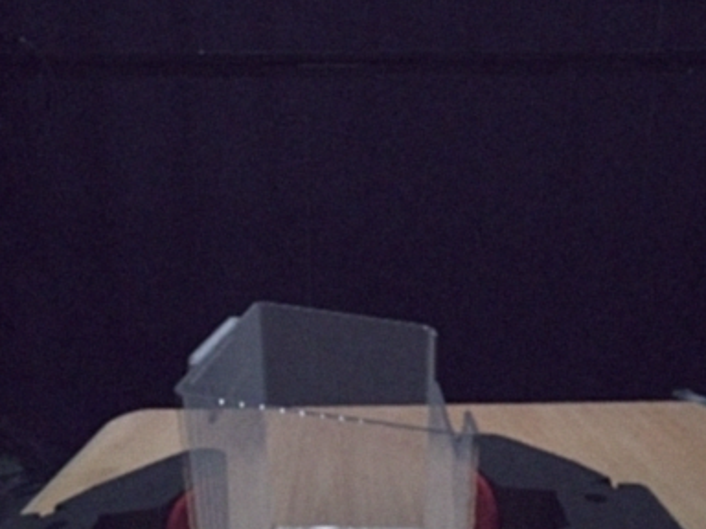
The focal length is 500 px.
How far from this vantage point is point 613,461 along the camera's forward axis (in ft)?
1.195

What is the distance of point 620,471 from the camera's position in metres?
0.353

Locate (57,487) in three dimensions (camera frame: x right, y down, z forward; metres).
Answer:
(-0.193, 0.146, 0.340)

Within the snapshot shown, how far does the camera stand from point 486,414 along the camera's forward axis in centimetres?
43.7

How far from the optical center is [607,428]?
1.348 ft

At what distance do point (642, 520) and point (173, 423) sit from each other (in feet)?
1.222

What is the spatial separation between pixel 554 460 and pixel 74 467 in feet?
1.086

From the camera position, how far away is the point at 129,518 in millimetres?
158

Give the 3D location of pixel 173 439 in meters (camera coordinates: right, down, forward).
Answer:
(-0.138, 0.136, 0.399)

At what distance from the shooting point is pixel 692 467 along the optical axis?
0.357 metres

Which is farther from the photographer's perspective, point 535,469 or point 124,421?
point 124,421

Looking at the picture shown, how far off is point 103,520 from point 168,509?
18 millimetres

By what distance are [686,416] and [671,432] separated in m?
0.041

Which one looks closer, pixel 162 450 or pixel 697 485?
pixel 697 485

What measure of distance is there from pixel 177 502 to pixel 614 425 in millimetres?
371

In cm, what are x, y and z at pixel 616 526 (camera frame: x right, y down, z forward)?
(6.8, 6.7, 13.3)

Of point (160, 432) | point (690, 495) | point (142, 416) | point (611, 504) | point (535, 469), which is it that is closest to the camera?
point (611, 504)

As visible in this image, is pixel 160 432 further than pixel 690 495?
Yes

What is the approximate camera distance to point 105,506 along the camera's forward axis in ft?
0.533

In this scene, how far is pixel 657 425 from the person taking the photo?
0.416 metres

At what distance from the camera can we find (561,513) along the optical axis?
14.5 centimetres

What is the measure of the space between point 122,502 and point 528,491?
5.00 inches

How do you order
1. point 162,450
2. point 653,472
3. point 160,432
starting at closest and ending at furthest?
point 653,472 → point 162,450 → point 160,432
